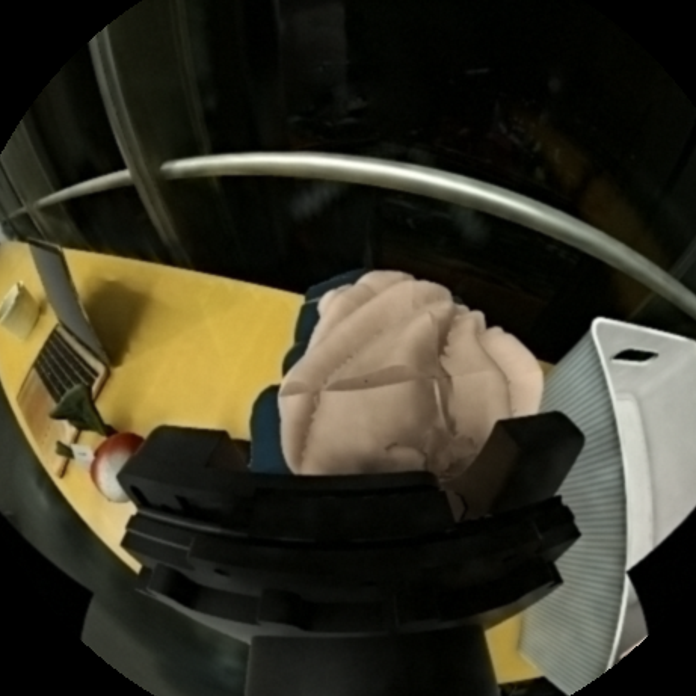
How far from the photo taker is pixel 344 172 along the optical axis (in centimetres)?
29.0

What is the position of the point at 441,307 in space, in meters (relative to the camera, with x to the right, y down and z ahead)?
(0.053, -0.023, 0.152)

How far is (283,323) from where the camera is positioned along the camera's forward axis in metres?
0.383

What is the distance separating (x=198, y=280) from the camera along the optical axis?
43.6 centimetres

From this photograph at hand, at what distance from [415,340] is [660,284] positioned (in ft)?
1.369

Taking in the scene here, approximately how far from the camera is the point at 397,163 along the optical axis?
0.890 feet

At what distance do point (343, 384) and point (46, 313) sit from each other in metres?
0.857

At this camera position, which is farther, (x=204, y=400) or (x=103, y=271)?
(x=103, y=271)

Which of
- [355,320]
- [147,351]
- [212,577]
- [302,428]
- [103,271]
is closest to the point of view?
[212,577]

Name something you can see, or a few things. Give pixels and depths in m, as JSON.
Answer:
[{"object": "red plush vegetable", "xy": [107, 453], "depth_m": 0.211}]

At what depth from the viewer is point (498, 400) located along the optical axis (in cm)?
11.2

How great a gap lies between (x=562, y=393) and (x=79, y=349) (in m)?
0.730

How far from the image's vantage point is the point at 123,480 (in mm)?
37

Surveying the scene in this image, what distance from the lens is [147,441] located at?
0.046 m

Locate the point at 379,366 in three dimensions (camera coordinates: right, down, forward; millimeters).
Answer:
(13, 7, 115)

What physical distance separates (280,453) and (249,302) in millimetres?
294

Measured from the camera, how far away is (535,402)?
12.0cm

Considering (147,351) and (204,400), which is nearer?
(204,400)
